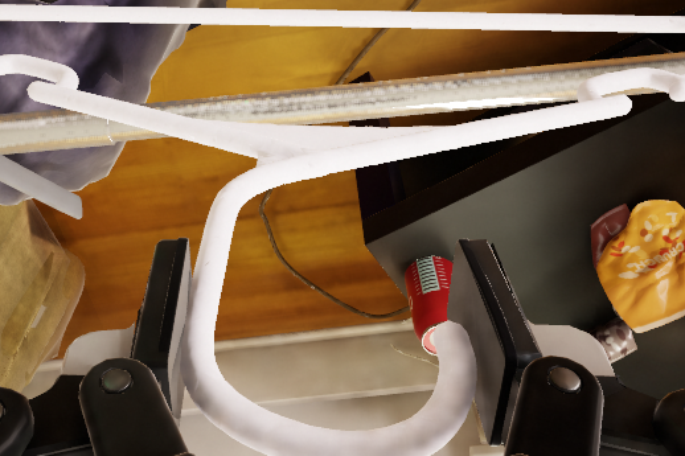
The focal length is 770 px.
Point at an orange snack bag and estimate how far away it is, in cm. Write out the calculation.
Pixel: (645, 261)
Endpoints: (642, 202), (642, 333)
Size in the image = 333 − 202 = 131 px
Physical size ≈ 15.1 cm
Depth = focal length × physical size ÷ size in the image = 770 × 15.1 ÷ 131 = 88.8 cm
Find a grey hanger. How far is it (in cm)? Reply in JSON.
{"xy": [8, 169], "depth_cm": 57.2}
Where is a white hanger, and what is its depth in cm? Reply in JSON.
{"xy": [423, 432], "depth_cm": 12.7}
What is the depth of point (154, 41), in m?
0.756
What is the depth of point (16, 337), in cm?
129.9
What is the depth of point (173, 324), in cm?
13.5
